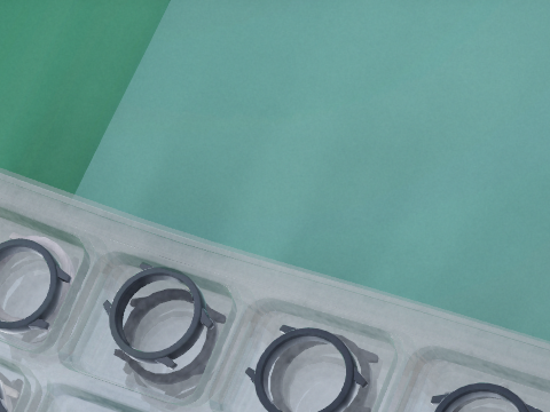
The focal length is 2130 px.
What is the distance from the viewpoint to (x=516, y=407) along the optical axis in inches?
39.09

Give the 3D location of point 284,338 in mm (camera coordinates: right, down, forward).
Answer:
(5, 65, 1040)

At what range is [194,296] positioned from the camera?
3.490ft

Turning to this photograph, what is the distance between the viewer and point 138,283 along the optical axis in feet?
3.543

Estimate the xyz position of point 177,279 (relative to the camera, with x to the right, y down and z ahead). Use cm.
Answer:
(-4.9, 3.7, 107.4)

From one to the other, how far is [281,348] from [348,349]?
3.5 cm

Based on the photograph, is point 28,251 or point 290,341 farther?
point 28,251

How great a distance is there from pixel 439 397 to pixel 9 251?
25.2 centimetres

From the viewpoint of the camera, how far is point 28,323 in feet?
3.575

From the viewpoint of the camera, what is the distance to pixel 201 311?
3.479ft

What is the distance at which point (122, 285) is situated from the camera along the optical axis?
3.545ft

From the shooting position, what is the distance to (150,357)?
1058mm

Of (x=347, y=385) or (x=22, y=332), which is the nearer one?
(x=347, y=385)

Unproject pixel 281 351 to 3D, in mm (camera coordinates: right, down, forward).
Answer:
(3, 72, 1046)

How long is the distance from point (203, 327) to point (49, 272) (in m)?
0.092

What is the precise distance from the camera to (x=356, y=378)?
3.354 ft

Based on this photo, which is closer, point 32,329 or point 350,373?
point 350,373

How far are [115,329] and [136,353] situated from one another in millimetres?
19

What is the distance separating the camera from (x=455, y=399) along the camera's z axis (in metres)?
1.003

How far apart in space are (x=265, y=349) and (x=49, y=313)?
0.124 metres
